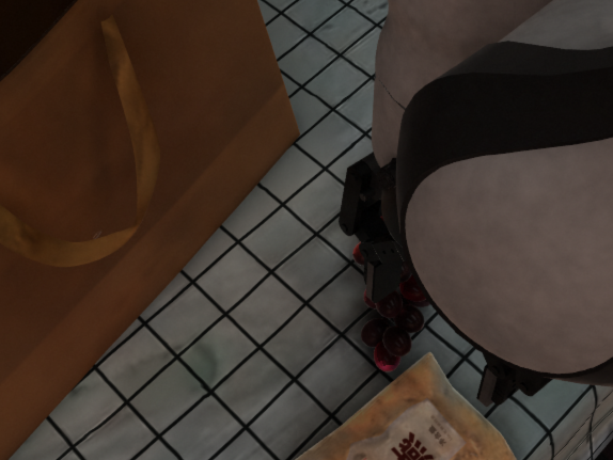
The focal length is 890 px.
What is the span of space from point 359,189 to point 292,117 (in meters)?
0.27

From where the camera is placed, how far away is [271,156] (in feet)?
2.42

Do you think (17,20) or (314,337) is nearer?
(17,20)

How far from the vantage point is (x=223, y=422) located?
63.9 cm

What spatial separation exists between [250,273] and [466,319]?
46.5 cm

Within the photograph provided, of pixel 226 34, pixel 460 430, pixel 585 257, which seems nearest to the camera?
pixel 585 257

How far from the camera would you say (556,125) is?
0.20 meters

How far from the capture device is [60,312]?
2.015 ft

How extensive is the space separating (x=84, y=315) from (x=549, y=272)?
48.2 cm

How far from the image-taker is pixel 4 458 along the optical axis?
63.6 centimetres

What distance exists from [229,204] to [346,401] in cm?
18.7

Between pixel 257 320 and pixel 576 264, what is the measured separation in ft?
1.60

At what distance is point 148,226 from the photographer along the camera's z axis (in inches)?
25.43

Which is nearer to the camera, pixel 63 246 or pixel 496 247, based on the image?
pixel 496 247

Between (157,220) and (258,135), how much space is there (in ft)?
0.38

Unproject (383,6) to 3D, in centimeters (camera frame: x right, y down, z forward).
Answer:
(7.2, -20.7, 82.7)

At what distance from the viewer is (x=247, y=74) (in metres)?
0.67

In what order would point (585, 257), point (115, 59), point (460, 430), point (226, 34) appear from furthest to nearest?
point (226, 34) → point (460, 430) → point (115, 59) → point (585, 257)

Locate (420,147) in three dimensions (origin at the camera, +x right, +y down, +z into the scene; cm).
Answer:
(2.9, -2.1, 23.1)

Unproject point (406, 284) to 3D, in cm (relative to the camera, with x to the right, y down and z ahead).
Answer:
(7.2, 3.9, 64.6)

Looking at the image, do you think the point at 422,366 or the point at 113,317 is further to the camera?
the point at 113,317

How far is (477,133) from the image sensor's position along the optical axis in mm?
213

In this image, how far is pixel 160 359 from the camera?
667 millimetres
